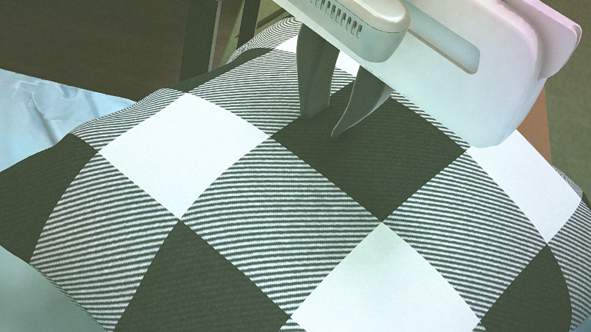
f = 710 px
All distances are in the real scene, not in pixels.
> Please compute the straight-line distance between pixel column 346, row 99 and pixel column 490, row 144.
143 millimetres
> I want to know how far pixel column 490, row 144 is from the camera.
363 millimetres
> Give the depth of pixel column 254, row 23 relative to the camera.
1387 millimetres
